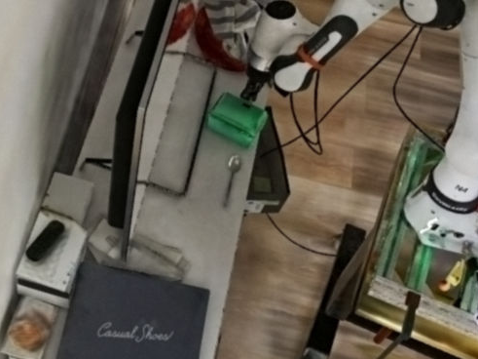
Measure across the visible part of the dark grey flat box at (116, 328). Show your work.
Real size ≈ 30.8 cm
Endpoints: (66, 318), (200, 347)
Apparent size = sqrt((200 - 66)^2 + (347 - 318)^2) = 137 px
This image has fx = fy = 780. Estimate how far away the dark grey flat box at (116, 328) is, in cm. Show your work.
Depth = focal length * real size / apparent size = 780 * 30.8 / 137 = 175.4 cm
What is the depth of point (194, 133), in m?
2.127
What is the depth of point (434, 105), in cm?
312.5
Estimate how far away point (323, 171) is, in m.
2.876
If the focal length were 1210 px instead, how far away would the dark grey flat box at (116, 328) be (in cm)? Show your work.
Depth = focal length * real size / apparent size = 1210 * 30.8 / 137 = 272.0 cm
